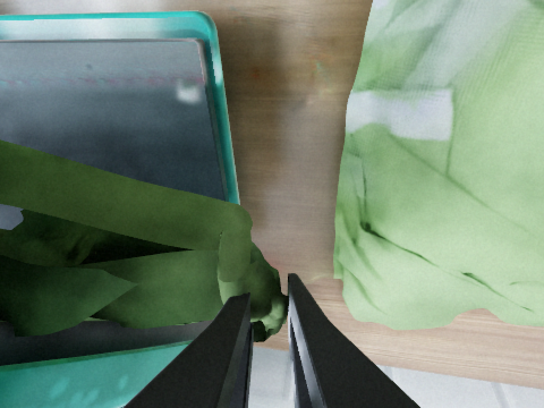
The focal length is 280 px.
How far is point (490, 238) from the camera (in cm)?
15.6
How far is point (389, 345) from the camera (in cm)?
37.8
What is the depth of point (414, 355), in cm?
38.2
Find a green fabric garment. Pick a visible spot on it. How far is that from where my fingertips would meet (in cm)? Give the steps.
Where the fingertips would meet: pixel (270, 286), depth: about 10.5 cm
Green fabric garment: pixel (96, 222), depth: about 8.3 cm
Ahead = object depth - fingertip depth = 8.3 - 10.5 = -2.2 cm
Right of the fingertips: about -5.1 cm
Down from the fingertips: about -2.5 cm
Distance = sqrt(ahead^2 + right^2 + down^2) = sqrt((-2.2)^2 + (-5.1)^2 + (-2.5)^2) = 6.1 cm
